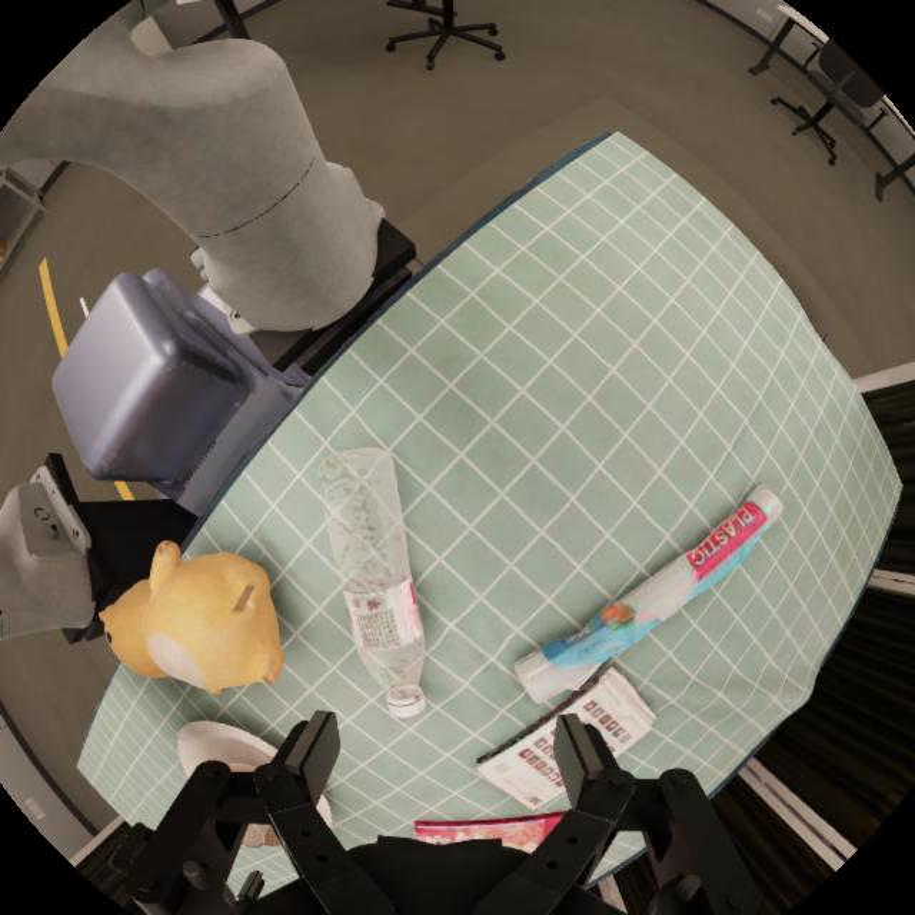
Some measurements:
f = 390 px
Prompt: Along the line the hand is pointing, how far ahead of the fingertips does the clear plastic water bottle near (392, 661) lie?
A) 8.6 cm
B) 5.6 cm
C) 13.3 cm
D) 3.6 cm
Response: C)

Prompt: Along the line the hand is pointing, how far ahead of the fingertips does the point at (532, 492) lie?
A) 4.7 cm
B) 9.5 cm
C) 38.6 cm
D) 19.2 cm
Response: D)

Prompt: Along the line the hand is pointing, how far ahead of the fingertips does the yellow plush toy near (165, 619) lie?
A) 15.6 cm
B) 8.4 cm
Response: B)

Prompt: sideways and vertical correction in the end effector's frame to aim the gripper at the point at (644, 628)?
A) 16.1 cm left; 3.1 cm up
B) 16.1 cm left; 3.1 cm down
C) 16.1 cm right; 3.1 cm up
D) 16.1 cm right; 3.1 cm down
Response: D)

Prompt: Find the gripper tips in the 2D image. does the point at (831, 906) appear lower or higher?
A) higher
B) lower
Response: B)

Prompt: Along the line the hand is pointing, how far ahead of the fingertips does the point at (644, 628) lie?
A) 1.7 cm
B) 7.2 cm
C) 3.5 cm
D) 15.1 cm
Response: D)

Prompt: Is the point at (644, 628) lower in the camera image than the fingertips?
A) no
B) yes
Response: A)

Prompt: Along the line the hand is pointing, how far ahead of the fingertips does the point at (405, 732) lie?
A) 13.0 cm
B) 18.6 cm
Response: B)

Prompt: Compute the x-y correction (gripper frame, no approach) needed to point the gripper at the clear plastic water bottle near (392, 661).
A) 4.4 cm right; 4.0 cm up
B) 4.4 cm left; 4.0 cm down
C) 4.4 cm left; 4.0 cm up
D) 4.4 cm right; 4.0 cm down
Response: B)

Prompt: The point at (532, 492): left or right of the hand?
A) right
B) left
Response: A)

